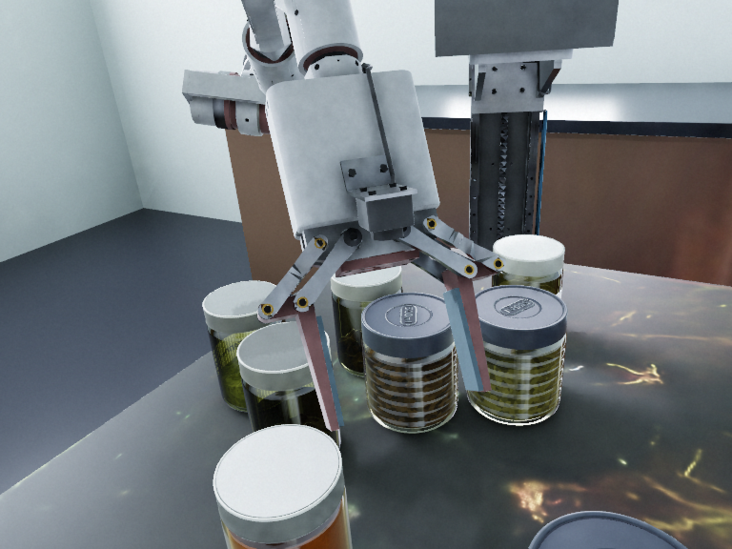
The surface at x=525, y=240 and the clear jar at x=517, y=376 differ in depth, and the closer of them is the clear jar at x=517, y=376.
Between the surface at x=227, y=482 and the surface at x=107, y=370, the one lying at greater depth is the surface at x=107, y=370.
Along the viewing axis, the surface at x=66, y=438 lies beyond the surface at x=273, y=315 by 1379 mm.
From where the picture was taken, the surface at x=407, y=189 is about 270 mm away.
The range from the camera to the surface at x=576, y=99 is 1770 mm.
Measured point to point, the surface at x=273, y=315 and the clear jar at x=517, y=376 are 279 mm apart.
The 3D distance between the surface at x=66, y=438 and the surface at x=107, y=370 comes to 361 mm.
